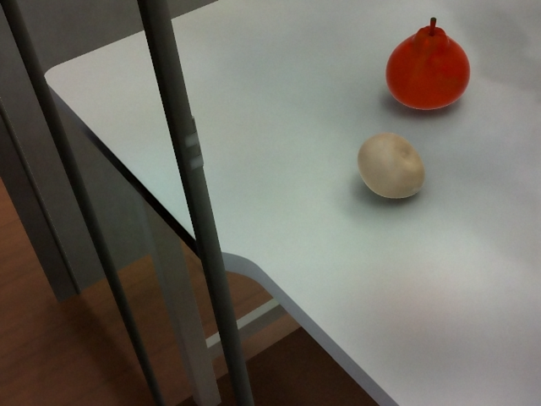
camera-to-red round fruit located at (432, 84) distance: 716 millimetres.
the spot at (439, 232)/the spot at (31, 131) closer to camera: The spot at (439, 232).
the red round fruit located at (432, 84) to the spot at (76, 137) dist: 891 millimetres.
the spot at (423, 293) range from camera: 576 millimetres.
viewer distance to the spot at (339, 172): 698 millimetres.
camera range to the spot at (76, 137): 1421 millimetres.
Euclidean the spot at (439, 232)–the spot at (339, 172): 122 millimetres.
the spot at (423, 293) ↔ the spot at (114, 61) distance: 519 millimetres.
